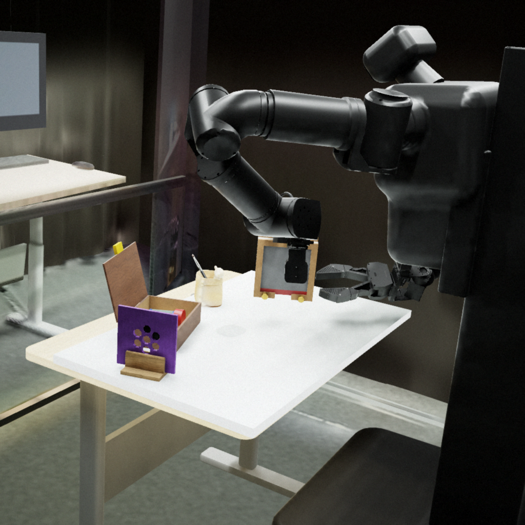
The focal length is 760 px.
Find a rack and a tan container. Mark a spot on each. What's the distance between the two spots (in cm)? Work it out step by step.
Rack: pixel (151, 371), depth ≈ 153.7 cm
Tan container: pixel (210, 297), depth ≈ 193.3 cm
Gap across the image ≈ 16.2 cm
Depth gap = 193.3 - 153.7 = 39.6 cm
Distance = √(gap across the image² + depth gap²) = √(16.2² + 39.6²) = 42.8 cm
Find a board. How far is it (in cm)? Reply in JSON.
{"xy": [125, 320], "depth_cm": 153.2}
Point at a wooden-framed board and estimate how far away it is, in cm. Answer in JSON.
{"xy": [257, 294], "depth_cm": 185.9}
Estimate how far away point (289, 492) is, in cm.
226.3
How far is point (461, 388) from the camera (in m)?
1.57
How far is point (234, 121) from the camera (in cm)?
126.3
